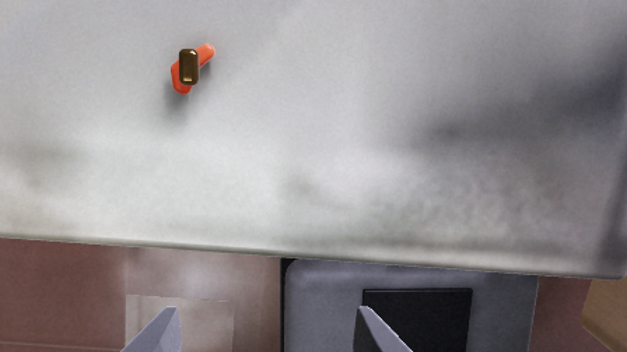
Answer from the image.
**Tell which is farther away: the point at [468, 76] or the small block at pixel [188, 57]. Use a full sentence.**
Measured from the camera, the farther of the point at [468, 76] and the small block at pixel [188, 57] is the point at [468, 76].

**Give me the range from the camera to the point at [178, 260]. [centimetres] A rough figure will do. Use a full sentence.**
The distance from the camera to the point at [178, 260] is 99 cm.

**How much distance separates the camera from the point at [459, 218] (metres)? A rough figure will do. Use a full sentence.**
The range from the camera to the point at [459, 218] is 0.22 m.

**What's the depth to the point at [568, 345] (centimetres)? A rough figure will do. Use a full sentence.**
The camera sees the point at [568, 345] at a depth of 114 cm.

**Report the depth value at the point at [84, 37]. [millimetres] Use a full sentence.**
Looking through the camera, the point at [84, 37] is about 183 mm away.

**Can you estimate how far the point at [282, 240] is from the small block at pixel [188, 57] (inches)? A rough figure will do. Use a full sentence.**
The real-world distance between the small block at pixel [188, 57] and the point at [282, 240] is approximately 4 in.

